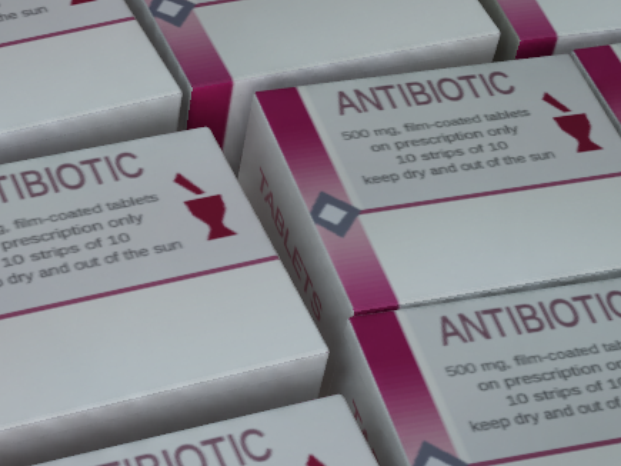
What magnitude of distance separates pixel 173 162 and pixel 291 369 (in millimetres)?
50

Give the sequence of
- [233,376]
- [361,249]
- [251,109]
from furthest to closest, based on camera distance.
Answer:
[251,109], [361,249], [233,376]

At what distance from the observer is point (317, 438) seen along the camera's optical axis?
30.9cm

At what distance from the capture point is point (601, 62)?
0.386 meters

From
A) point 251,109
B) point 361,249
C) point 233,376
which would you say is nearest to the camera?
point 233,376

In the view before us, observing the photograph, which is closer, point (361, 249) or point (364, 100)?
point (361, 249)

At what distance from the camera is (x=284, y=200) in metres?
0.355

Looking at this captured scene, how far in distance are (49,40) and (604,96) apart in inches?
4.35

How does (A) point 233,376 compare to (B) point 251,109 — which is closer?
(A) point 233,376

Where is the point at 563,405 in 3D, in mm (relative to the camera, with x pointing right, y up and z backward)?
(43, -29, -322)

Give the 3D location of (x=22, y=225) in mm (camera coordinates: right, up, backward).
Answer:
(-50, 1, -331)

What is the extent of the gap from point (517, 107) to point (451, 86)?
1.4 centimetres

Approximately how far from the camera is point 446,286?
33.7 cm

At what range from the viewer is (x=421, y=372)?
322 millimetres

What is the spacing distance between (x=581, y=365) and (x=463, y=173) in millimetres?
48

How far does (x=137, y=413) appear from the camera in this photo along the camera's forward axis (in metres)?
0.312

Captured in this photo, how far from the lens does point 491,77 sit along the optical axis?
37.8cm

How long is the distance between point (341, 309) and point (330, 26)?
72 mm

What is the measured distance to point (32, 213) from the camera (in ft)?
1.093

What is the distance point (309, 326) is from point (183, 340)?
0.022 meters

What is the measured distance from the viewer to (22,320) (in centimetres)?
31.6

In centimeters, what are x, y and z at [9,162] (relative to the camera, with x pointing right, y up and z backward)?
(-5.6, 1.3, -35.2)
